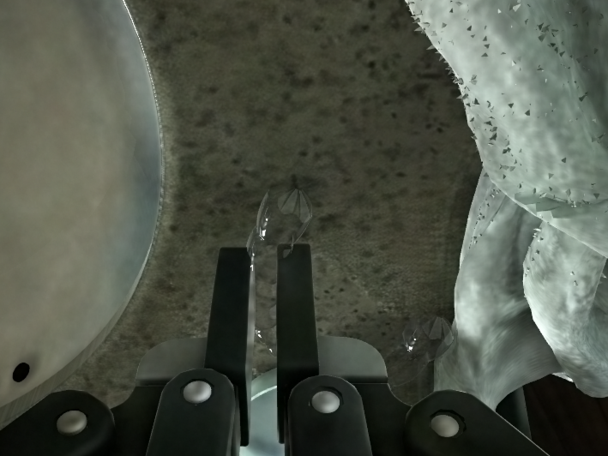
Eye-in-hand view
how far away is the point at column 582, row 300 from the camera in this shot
23.8 centimeters.

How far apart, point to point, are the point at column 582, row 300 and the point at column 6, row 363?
31.4 centimeters.

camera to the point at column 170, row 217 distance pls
27.7 centimeters.

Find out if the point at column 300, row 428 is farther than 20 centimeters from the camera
No.

